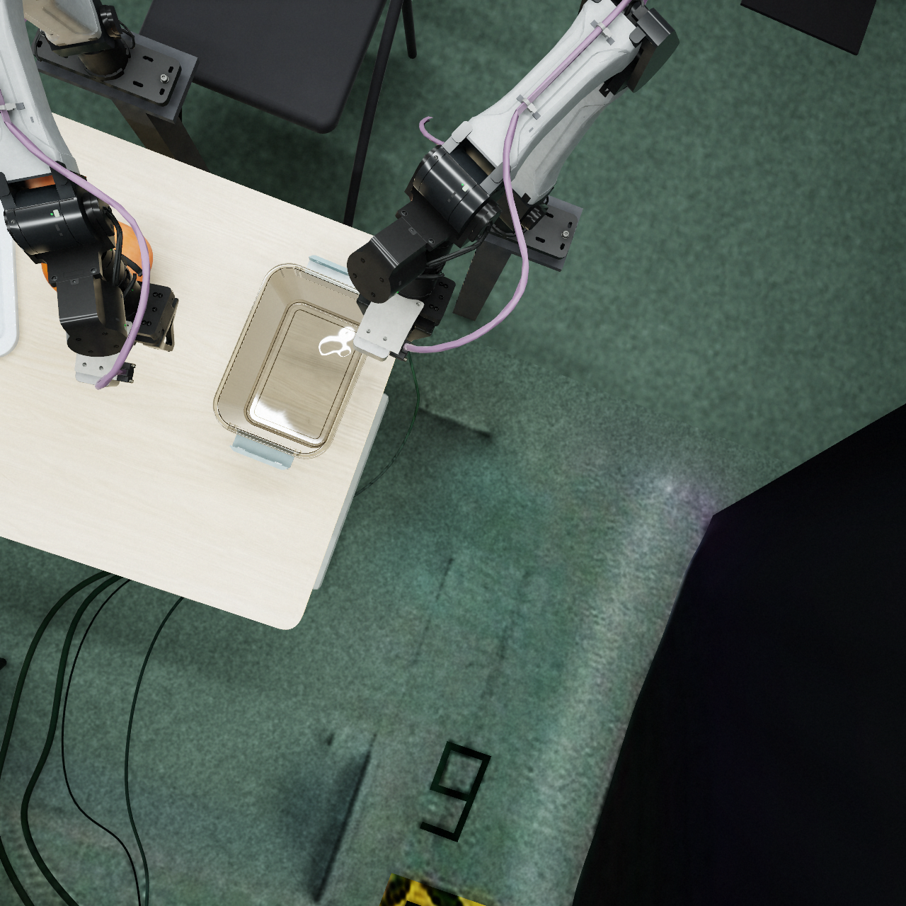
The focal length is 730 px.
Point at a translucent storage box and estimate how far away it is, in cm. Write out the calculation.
Location: (306, 340)
Opposite edges: (256, 460), (336, 264)
Size in pixels = sqrt((336 - 256)**2 + (460 - 264)**2) = 212 px
Physical size ~ 28.6 cm
Distance = focal length * physical size / size in pixels = 730 * 28.6 / 212 = 98.5 cm
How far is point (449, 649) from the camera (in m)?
1.679
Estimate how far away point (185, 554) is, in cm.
106.5
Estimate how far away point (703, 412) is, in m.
1.757
